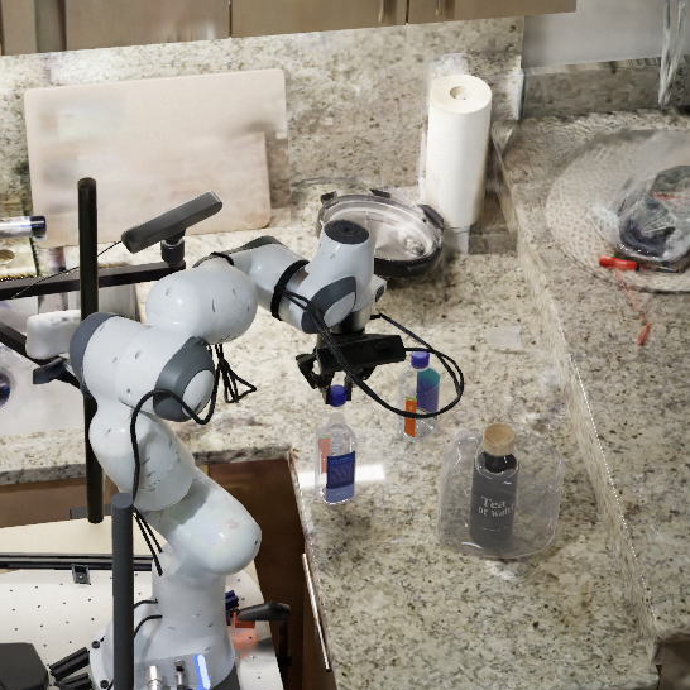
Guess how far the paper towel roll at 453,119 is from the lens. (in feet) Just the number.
15
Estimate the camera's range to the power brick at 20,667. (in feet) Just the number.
14
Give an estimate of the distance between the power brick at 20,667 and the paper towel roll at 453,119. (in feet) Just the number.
4
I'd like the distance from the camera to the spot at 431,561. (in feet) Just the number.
14
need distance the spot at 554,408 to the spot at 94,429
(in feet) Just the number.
4
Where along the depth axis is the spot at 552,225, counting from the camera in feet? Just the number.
15
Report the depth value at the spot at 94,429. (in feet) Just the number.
12
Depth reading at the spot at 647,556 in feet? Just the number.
14
